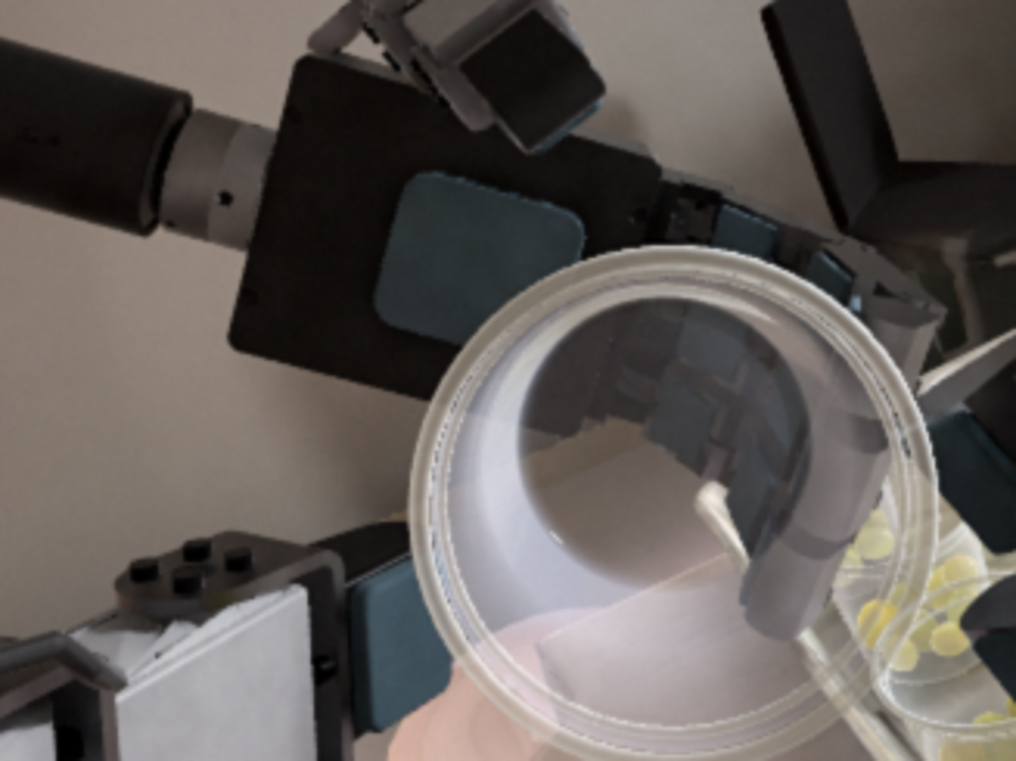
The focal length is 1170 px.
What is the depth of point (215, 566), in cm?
15.3
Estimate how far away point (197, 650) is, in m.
0.138
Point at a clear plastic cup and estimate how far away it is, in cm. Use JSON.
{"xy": [626, 439], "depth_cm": 22.7}
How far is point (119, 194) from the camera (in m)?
0.363
